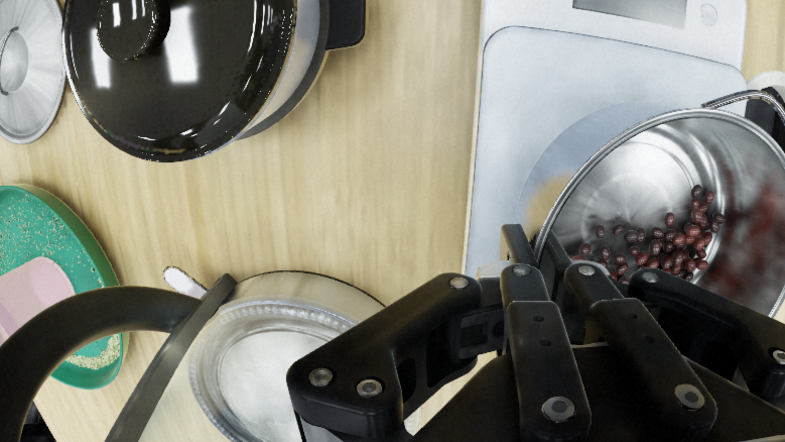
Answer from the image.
Does pointing the jaws straight at the silver lid at pixel (14,74) require an upward or a downward shift in the gripper camera image? Answer in a sentence.
Aiming the end effector at the silver lid at pixel (14,74) requires, in the camera image, a move up.
Please estimate how far the silver lid at pixel (14,74) lies ahead of the gripper tips along its pointing axis. Answer in cm. No need to be exact. Answer in a sentence.
Along the tool axis, the silver lid at pixel (14,74) sits beyond the tool tip by 8 cm.
Do I correct left or right to get aligned with the silver lid at pixel (14,74)? Answer in a sentence.
Aligning the TCP with the silver lid at pixel (14,74) requires a shift to the left.
